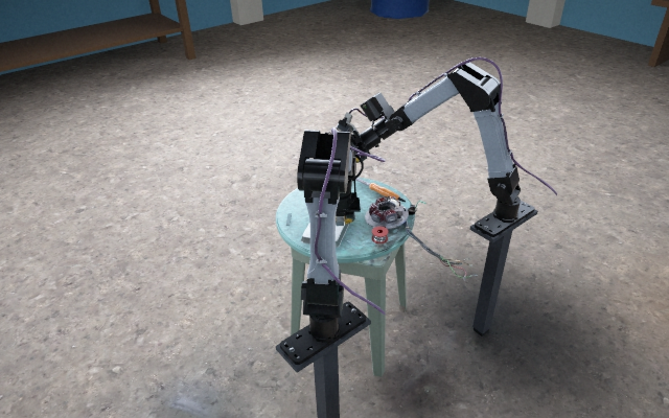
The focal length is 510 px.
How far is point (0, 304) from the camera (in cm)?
191.5
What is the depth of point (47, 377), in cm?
164.5
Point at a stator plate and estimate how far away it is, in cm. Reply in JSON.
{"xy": [384, 210], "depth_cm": 148.1}
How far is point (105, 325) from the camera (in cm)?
182.0
